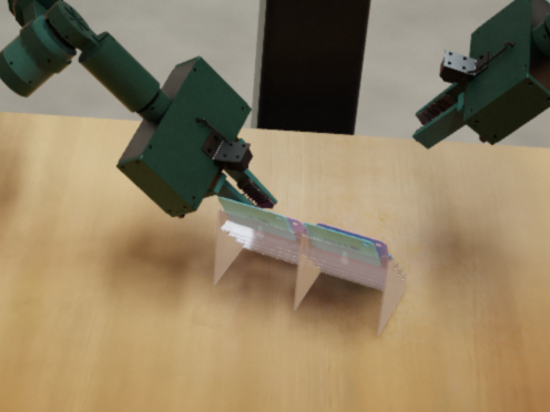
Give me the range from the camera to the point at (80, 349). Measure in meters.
about 1.50 metres

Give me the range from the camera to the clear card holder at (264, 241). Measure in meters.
about 1.55 metres

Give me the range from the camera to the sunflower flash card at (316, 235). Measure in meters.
about 1.51 metres

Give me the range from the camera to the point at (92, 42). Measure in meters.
about 1.44 metres

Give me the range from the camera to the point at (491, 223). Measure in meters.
about 1.75 metres

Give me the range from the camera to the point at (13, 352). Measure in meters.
about 1.49 metres

